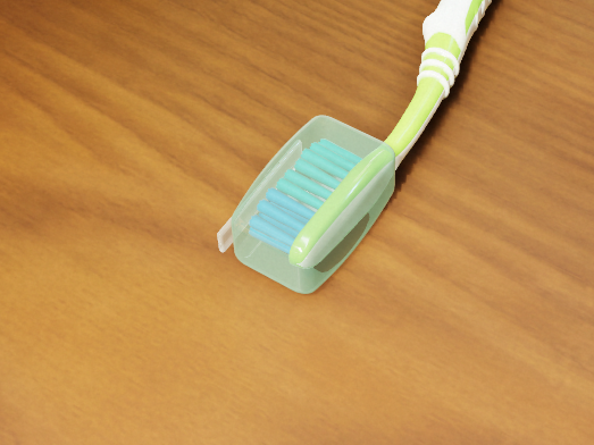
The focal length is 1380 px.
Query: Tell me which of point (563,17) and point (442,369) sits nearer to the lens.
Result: point (442,369)
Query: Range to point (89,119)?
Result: ~323 millimetres
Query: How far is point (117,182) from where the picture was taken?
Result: ~311 millimetres
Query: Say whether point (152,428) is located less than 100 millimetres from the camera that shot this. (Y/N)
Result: N
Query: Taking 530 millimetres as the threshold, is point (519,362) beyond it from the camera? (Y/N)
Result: N
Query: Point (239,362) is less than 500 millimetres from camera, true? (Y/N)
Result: Y
